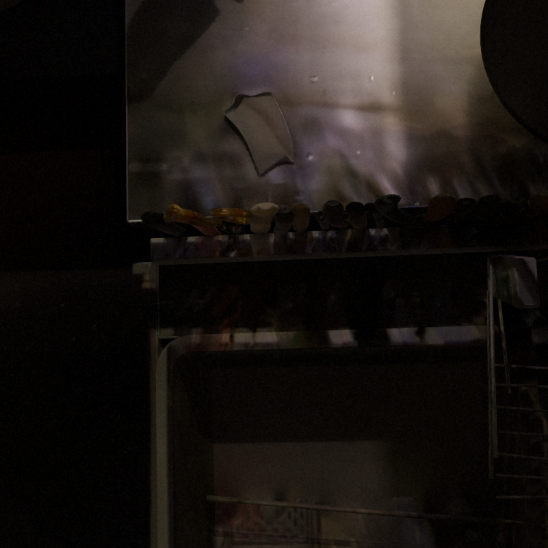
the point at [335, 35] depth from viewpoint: 117.3 cm
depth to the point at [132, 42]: 119.9 cm
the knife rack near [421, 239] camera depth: 113.1 cm
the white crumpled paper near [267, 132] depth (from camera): 115.6 cm
